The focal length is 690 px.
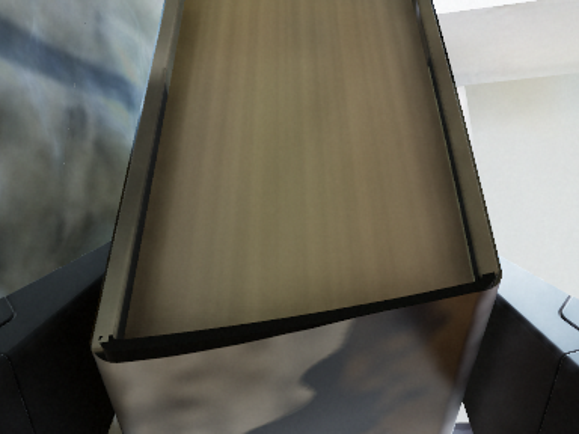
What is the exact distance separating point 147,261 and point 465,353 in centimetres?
4.6

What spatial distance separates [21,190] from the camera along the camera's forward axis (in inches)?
7.57

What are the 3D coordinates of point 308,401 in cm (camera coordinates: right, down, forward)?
(0.3, 2.5, 9.5)

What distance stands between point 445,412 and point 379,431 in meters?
0.01

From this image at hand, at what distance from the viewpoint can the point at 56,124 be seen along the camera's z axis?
0.680 feet

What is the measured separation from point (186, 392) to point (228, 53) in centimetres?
6.9

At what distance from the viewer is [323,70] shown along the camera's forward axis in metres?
0.13

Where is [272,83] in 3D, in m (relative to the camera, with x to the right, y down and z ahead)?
(-0.003, -0.024, 0.124)

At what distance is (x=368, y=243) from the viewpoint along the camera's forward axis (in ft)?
0.32

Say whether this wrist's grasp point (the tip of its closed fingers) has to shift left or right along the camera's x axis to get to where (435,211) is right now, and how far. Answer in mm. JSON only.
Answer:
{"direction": "right", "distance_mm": 20}

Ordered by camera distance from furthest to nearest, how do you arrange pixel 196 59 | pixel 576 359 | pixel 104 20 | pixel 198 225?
pixel 104 20 > pixel 196 59 > pixel 198 225 > pixel 576 359

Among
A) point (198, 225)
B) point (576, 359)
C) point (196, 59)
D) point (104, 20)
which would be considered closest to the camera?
point (576, 359)

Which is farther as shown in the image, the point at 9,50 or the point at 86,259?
the point at 9,50

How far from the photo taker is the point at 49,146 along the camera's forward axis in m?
0.20

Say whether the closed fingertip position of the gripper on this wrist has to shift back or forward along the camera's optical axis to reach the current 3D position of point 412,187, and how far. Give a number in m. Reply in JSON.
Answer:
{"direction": "back", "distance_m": 0.029}

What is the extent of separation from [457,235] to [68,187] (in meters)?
0.14

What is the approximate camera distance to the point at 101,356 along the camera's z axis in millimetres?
84

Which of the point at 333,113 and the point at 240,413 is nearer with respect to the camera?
the point at 240,413

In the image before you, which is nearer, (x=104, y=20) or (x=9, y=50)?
(x=9, y=50)

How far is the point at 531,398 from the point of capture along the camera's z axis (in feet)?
0.29

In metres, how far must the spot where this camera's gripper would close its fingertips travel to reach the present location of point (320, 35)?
0.04

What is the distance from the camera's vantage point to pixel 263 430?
9.7 cm

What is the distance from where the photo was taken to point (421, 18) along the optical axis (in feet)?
0.44

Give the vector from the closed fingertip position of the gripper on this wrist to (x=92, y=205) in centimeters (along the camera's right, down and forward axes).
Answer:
(-6.2, -0.9, 8.2)

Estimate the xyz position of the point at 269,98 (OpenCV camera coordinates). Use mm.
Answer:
(-4, -21, 121)
